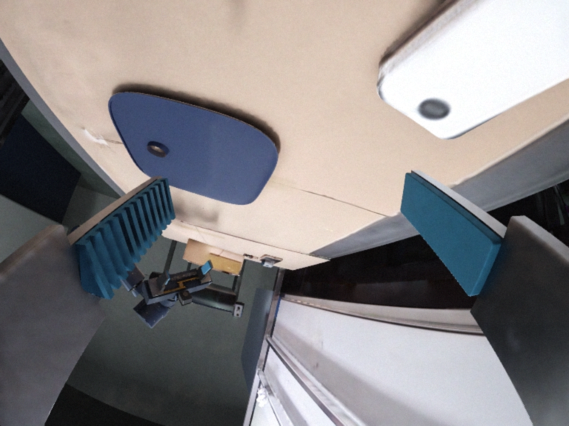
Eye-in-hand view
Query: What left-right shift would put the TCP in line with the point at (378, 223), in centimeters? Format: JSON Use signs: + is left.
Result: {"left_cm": -15.6}
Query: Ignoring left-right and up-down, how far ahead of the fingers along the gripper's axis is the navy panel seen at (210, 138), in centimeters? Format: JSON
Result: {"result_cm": 18.1}
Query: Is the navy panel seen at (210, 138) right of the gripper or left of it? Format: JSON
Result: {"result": "left"}
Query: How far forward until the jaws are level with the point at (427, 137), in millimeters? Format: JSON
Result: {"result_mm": 114}
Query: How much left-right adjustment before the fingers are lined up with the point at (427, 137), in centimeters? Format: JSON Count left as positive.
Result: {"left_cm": -12.0}
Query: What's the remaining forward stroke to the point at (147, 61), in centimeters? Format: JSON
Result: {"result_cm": 11.4}
